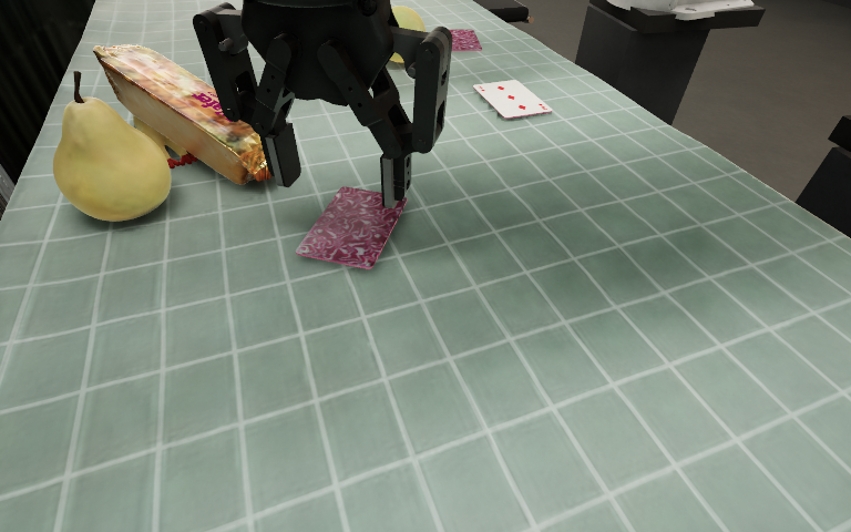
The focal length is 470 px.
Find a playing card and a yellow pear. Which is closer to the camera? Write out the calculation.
Playing card: pixel (501, 99), depth ≈ 51.2 cm
Yellow pear: pixel (119, 164), depth ≈ 31.5 cm
Depths: 31.5 < 51.2
Closer to the camera: yellow pear
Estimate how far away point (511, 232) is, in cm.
34.9
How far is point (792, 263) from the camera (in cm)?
32.7
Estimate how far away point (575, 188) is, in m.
0.390
